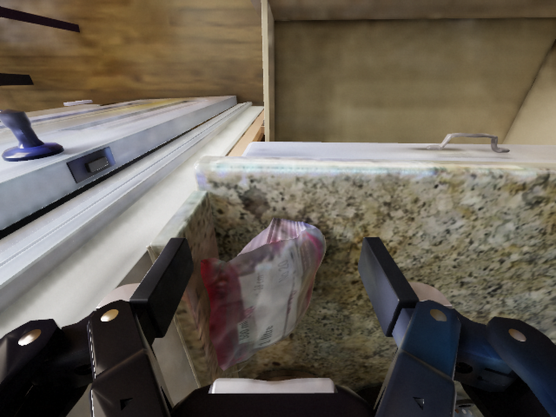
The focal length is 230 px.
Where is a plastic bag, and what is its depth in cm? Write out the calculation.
Location: (255, 309)
Endpoints: (209, 322), (324, 254)
Apparent span = √((324 − 209)² + (322 − 254)²) = 134 px
Real span ≈ 15.0 cm
Distance from the camera = focal length × real span ÷ apparent span = 230 × 15.0 ÷ 134 = 25.7 cm
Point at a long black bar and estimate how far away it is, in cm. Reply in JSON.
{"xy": [8, 15], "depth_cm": 69.9}
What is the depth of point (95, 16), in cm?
91.3
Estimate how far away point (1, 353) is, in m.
0.059
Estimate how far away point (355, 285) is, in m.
0.340
